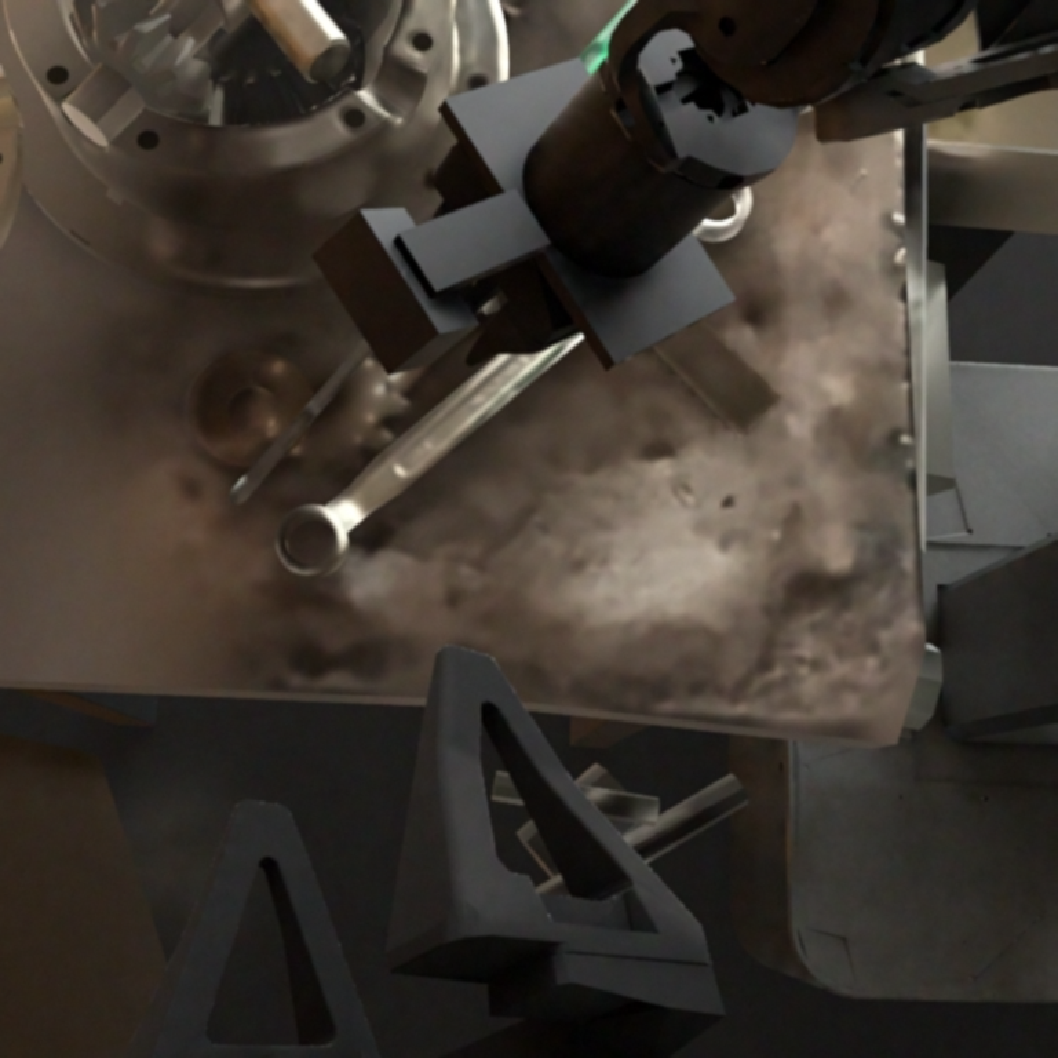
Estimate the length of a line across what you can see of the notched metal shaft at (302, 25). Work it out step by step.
Actual size ≈ 2.0 cm
Endpoints: (279, 45), (323, 10)
Size in pixels = √((323 − 279)² + (45 − 10)²) = 56 px
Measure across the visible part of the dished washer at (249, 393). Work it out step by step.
Actual size ≈ 4.8 cm
Endpoints: (203, 447), (282, 356)
Size in pixels = √((282 − 203)² + (447 − 356)²) = 121 px
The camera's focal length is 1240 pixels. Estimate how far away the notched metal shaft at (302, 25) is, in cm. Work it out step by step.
Distance = focal length × actual size / size in pixels = 1240 × 2.0 / 56 = 44.3 cm
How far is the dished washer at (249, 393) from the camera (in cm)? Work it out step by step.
Distance = focal length × actual size / size in pixels = 1240 × 4.8 / 121 = 49.2 cm
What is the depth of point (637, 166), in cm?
36.3
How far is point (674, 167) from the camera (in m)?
0.351
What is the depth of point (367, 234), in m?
0.353
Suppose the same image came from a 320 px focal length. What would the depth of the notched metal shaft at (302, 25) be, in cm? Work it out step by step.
Distance = focal length × actual size / size in pixels = 320 × 2.0 / 56 = 11.4 cm
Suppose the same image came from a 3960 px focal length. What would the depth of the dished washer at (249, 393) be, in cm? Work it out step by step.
Distance = focal length × actual size / size in pixels = 3960 × 4.8 / 121 = 157.1 cm
